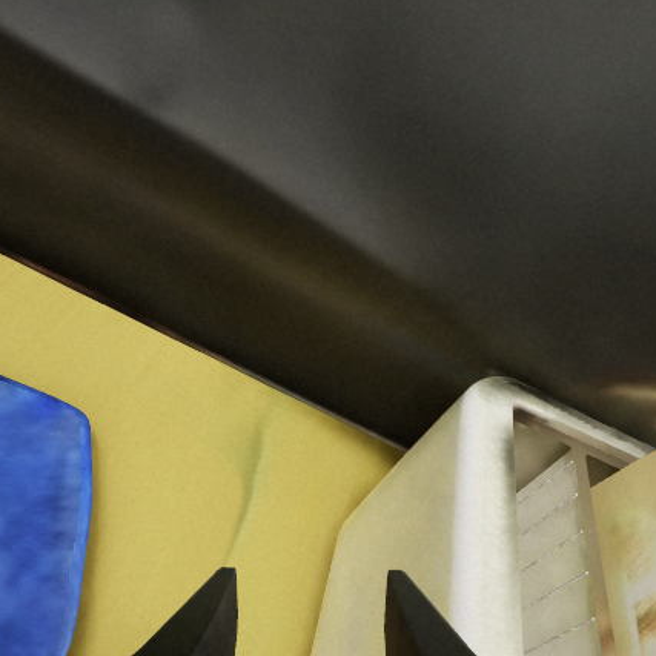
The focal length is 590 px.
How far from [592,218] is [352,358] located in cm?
20.6

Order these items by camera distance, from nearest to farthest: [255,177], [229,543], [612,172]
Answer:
[612,172], [255,177], [229,543]

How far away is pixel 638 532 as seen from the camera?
24.4 cm

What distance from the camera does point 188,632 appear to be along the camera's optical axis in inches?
3.15

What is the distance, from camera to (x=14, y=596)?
25.8 cm

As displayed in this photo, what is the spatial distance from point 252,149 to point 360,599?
21.3 cm

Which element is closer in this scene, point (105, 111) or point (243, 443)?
point (105, 111)

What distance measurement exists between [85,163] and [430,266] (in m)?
0.210

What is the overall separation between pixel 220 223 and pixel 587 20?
0.630 ft

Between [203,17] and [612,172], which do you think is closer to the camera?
[612,172]

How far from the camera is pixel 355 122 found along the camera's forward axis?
24.8 cm

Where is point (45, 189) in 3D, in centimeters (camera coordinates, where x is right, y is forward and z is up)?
(-18.2, 38.0, 8.9)

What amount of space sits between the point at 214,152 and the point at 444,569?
20.4 cm

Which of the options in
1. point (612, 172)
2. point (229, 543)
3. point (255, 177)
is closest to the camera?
point (612, 172)

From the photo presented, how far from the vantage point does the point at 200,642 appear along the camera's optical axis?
0.258 feet

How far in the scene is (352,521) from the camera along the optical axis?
34.3 centimetres

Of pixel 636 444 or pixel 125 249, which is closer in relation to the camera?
pixel 636 444

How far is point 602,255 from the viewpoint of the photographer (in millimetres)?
226

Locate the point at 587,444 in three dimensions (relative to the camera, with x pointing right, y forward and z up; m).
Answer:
(0.126, 0.283, -0.057)

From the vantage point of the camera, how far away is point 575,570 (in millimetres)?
243

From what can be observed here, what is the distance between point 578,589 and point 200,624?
0.673 ft

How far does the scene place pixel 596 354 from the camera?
0.245 meters

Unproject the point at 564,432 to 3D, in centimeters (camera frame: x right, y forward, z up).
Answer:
(11.4, 28.2, -5.0)
